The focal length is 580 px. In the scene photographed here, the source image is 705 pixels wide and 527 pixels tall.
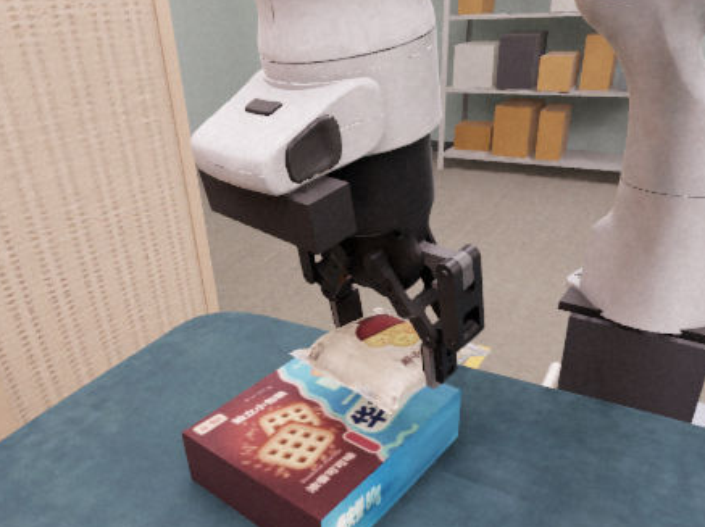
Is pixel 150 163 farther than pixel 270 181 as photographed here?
Yes

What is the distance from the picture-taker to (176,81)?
1.043 m

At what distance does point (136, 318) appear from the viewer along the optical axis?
105.2cm

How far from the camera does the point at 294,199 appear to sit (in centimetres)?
25.8

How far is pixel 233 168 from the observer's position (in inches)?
10.26

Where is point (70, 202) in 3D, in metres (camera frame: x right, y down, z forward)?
(-0.439, -0.094, 0.904)

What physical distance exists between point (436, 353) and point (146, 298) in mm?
830

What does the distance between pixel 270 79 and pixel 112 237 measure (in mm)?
785

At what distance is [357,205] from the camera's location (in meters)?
0.305

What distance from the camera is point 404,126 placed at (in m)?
0.283

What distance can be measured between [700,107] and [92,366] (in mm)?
937

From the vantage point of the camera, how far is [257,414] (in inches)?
16.84

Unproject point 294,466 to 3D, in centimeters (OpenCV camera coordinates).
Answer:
(-3.9, 13.5, 37.7)

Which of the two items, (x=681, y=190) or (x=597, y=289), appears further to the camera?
(x=597, y=289)

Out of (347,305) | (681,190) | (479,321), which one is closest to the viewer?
(479,321)

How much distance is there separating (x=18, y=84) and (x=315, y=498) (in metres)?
0.746

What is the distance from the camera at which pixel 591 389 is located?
0.664 meters
